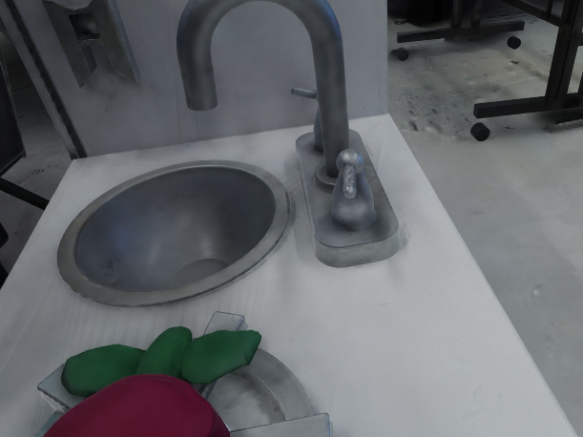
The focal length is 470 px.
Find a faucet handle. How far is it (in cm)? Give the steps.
Pixel: (357, 199)
Edges: (333, 190), (370, 190)
Apparent size = 370 - 333 = 37 px
True size ≈ 2.4 cm
Depth = focal length · true size / apparent size = 470 · 2.4 / 37 = 30.5 cm
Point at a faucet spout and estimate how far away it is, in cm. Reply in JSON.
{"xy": [202, 93], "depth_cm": 28.1}
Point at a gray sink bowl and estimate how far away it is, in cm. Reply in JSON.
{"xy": [112, 245], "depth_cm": 36.9}
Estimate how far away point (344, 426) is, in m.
0.21
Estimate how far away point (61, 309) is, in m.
0.28
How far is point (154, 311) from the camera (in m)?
0.28
